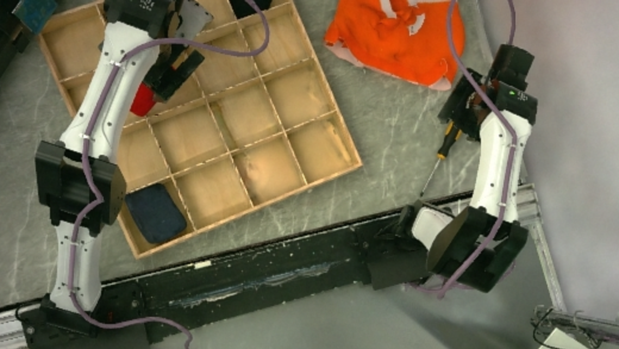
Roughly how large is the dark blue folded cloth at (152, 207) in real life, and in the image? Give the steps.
Physical size ≈ 10.1 cm
Edge pixels: (141, 188), (170, 238)
Size in the image = √((170 − 141)² + (238 − 188)²) = 58 px
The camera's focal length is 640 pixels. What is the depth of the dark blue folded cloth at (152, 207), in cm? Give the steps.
Depth = focal length × physical size / size in the image = 640 × 10.1 / 58 = 111.4 cm
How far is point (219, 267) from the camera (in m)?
1.198
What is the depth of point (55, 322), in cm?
99.6
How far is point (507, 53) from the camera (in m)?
1.000
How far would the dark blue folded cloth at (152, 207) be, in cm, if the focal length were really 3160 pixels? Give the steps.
Depth = focal length × physical size / size in the image = 3160 × 10.1 / 58 = 550.3 cm
